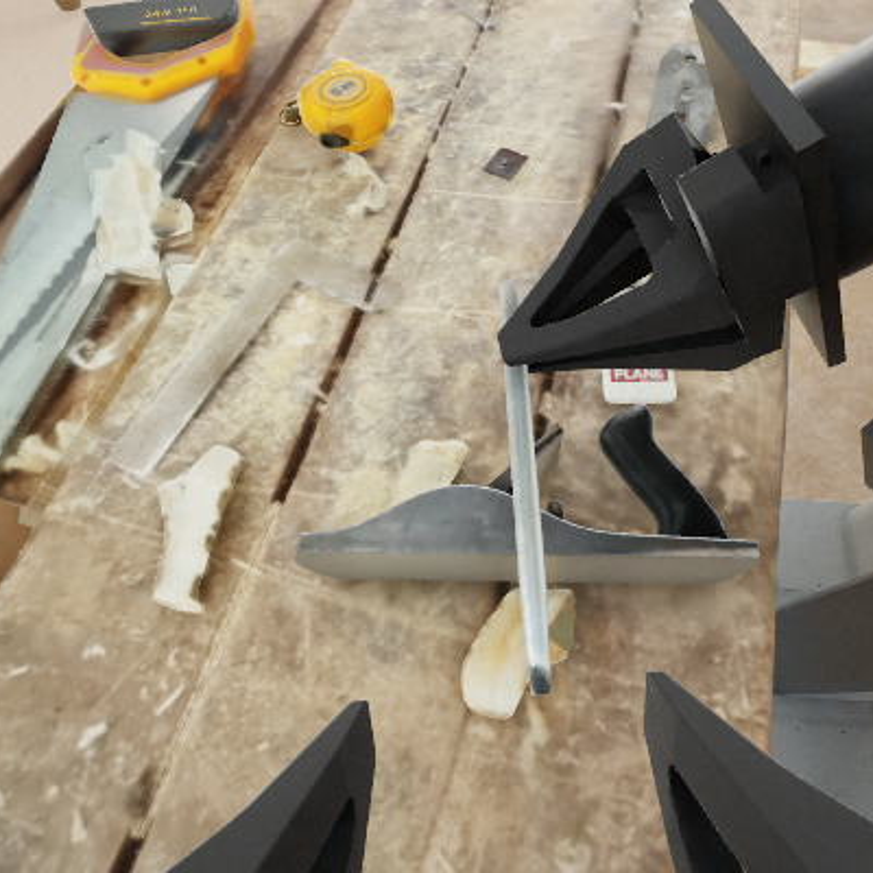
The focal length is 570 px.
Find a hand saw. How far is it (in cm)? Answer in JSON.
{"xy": [29, 308], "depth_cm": 41.2}
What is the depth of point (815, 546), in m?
0.94
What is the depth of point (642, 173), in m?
0.17
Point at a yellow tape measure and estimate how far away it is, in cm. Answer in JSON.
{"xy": [365, 114], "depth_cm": 41.8}
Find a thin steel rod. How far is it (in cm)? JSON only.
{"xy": [520, 393], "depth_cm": 19.6}
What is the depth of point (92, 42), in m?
0.51
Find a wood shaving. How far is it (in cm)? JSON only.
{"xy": [129, 193], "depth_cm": 43.4}
